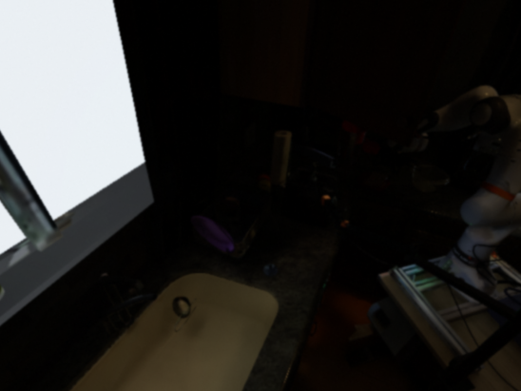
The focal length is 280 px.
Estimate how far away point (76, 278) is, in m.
0.803
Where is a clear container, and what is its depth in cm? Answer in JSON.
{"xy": [430, 179], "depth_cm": 157.9}
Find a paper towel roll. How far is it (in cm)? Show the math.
Location: (276, 173)
Edges: (277, 184), (283, 130)
Span in the image = √((283 - 277)² + (184 - 130)²) = 54 px
Real span ≈ 28.1 cm
Distance = focal length · real span / span in the image = 280 · 28.1 / 54 = 145.7 cm
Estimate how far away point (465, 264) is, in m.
1.089
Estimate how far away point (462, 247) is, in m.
1.088
